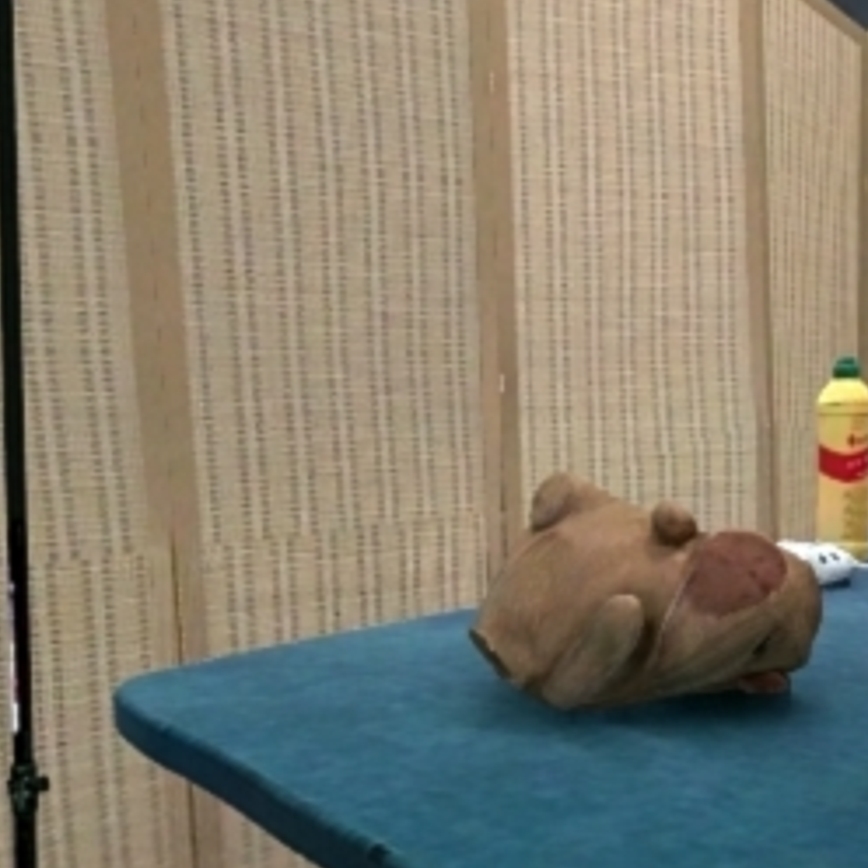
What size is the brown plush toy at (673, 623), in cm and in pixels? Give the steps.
Physical span ≈ 19.8 cm
Opposite edges: (500, 566), (804, 667)
Span in the image = sqrt((804 - 500)^2 + (667 - 566)^2) = 320 px
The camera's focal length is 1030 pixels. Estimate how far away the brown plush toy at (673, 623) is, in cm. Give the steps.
Distance from the camera = focal length * physical span / span in the image = 1030 * 19.8 / 320 = 63.7 cm
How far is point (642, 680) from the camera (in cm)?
62.9
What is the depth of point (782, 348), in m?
1.859
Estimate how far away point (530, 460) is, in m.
1.648
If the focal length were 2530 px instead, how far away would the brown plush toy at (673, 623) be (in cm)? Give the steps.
Distance from the camera = focal length * physical span / span in the image = 2530 * 19.8 / 320 = 156.5 cm
